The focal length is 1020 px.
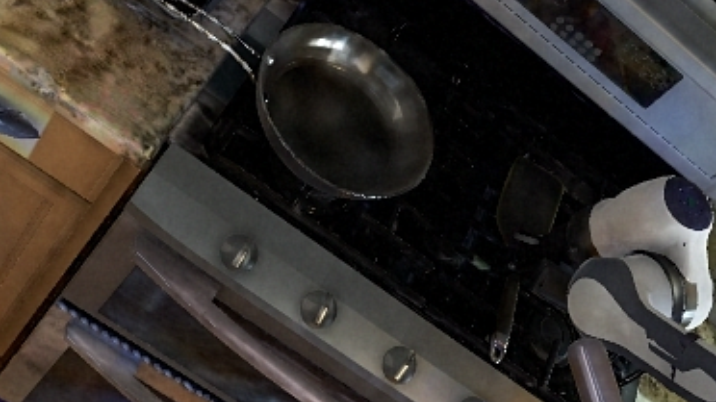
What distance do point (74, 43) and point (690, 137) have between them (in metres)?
0.913

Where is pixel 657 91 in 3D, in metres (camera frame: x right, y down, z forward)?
(0.457, -0.167, 1.525)

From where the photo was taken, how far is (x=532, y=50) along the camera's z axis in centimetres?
156.6

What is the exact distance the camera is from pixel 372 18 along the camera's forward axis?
160.3cm

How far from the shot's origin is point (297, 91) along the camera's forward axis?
4.540 ft

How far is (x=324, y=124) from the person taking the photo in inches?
54.40

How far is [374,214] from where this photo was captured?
1.422 m

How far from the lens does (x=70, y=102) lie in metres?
1.237

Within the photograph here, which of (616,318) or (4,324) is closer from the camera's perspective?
(616,318)

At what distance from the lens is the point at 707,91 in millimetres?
1500

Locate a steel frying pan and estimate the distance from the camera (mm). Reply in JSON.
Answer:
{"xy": [314, 116], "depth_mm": 1379}

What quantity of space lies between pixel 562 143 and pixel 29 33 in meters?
0.848

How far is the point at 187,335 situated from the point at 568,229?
0.544 m

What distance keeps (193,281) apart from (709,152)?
824 mm

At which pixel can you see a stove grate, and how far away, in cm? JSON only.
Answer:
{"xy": [470, 256], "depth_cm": 141.8}

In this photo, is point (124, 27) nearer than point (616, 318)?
No

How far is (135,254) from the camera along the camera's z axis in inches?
49.95

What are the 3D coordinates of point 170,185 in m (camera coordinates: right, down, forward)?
(-0.223, -0.018, 1.237)

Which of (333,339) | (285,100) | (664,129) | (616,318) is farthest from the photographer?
(664,129)
